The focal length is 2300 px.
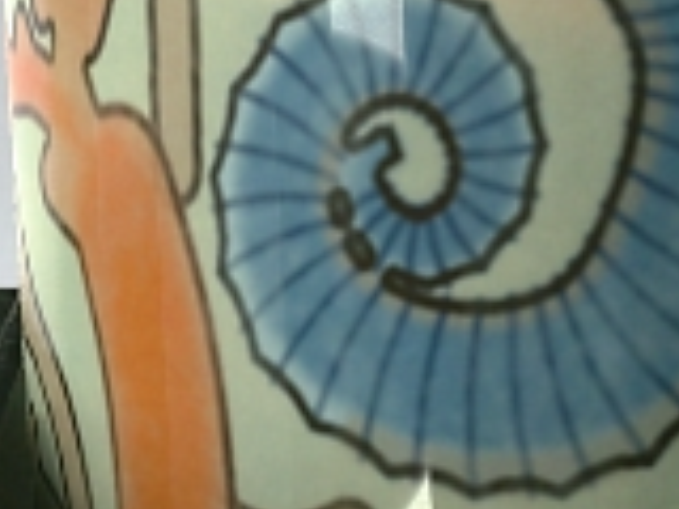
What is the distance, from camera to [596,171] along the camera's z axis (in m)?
0.126

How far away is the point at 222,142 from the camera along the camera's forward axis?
13.4 centimetres

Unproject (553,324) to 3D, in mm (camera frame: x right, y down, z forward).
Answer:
(12, 4, 127)

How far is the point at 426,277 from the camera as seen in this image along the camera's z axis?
0.421 feet

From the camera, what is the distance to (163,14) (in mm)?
137

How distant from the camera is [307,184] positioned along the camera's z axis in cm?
13.1

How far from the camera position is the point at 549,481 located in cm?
12.7

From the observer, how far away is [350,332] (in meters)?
0.130

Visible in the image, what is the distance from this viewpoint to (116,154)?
0.462 feet

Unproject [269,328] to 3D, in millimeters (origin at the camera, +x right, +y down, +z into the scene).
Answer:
(-4, 4, 133)

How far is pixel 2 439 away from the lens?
0.501ft

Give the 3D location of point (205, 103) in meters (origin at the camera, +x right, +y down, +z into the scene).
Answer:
(-0.008, -0.009, 0.135)
